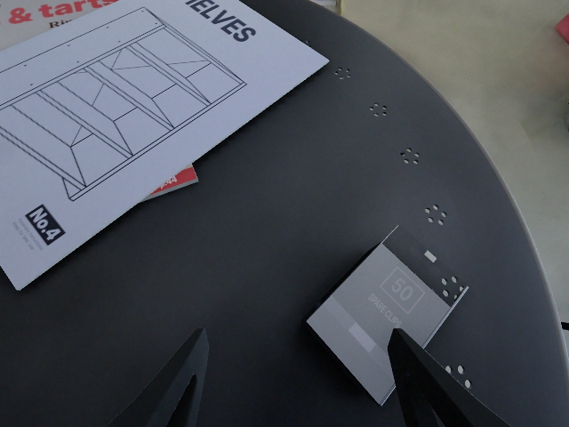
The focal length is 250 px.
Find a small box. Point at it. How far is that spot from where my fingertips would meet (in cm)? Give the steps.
Where the fingertips would meet: pixel (298, 336), depth ≈ 10.3 cm
Small box: pixel (384, 281), depth ≈ 14.8 cm
Forward = object depth − fingertip depth = 14.8 − 10.3 = 4.5 cm
Right of the fingertips ≈ 5.3 cm
Down from the fingertips ≈ -1.0 cm
Distance = √(forward² + right² + down²) = √(4.5² + 5.3² + (-1.0)²) = 7.0 cm
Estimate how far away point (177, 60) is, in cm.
23.3
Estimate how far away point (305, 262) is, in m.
0.173
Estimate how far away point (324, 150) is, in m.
0.211
